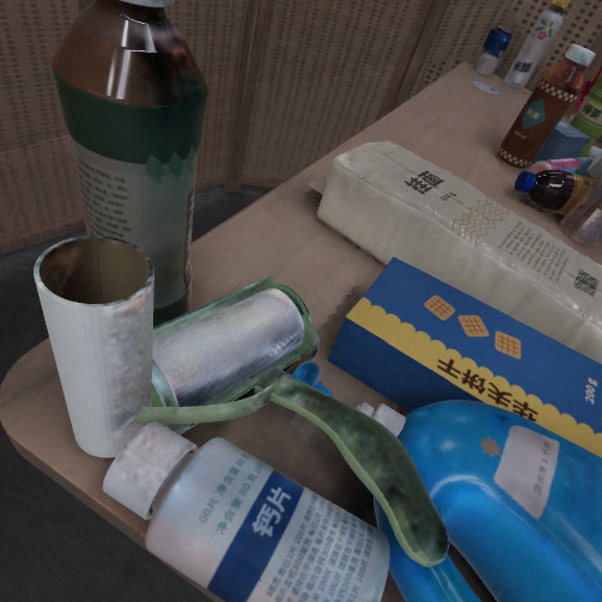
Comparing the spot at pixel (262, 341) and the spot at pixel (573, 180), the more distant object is the spot at pixel (573, 180).
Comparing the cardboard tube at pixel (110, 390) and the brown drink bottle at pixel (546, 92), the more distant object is the brown drink bottle.
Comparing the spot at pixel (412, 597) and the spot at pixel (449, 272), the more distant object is the spot at pixel (449, 272).
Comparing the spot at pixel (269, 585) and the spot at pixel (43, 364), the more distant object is the spot at pixel (43, 364).
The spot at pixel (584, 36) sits 1.145 meters from the camera.
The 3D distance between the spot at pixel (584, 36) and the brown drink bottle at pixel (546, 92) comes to 0.785 meters.
